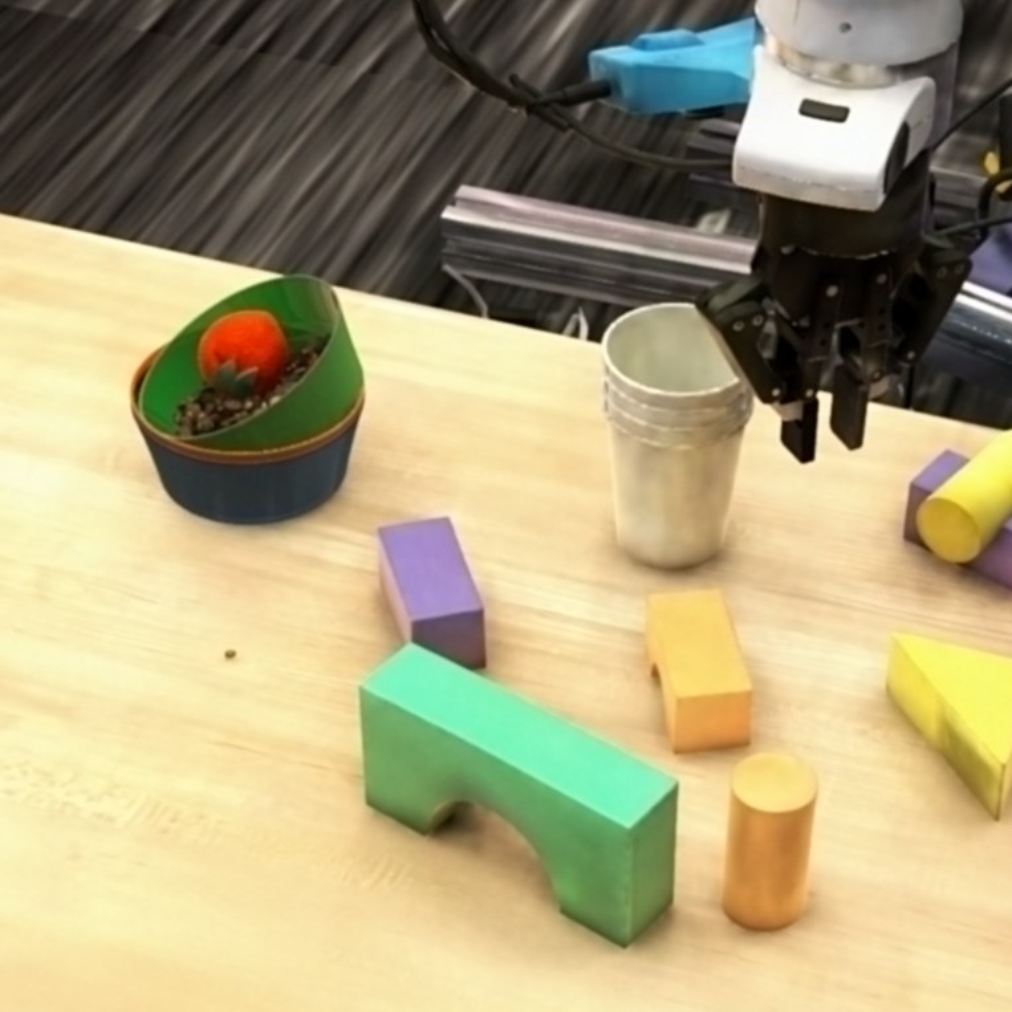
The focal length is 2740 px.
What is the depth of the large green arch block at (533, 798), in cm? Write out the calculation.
Real span: about 16.3 cm
Opposite edges: (359, 702), (675, 877)
Apparent span = sqrt((675 - 359)^2 + (877 - 702)^2) = 361 px
Depth = focal length * real span / apparent span = 2740 * 16.3 / 361 = 123.7 cm
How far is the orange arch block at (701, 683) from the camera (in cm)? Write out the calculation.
Real span: about 8.4 cm
Opposite edges: (675, 592), (720, 749)
Apparent span = sqrt((720 - 675)^2 + (749 - 592)^2) = 163 px
Depth = focal length * real span / apparent span = 2740 * 8.4 / 163 = 141.2 cm
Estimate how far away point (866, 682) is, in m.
1.370
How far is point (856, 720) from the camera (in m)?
1.347
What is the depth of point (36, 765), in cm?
128.0
